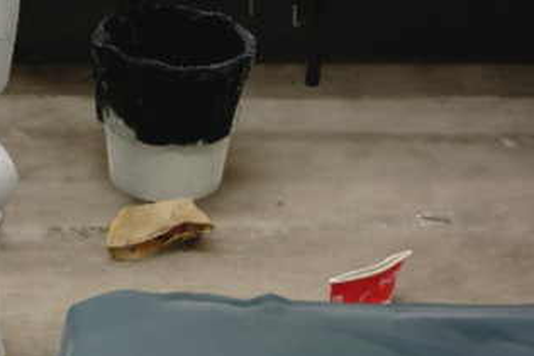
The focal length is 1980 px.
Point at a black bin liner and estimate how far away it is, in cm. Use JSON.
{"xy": [197, 75], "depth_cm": 324.4}
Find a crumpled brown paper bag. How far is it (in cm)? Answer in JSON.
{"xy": [150, 231], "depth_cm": 323.5}
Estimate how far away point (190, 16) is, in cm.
346.3
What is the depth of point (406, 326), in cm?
249.7
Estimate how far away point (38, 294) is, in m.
3.130
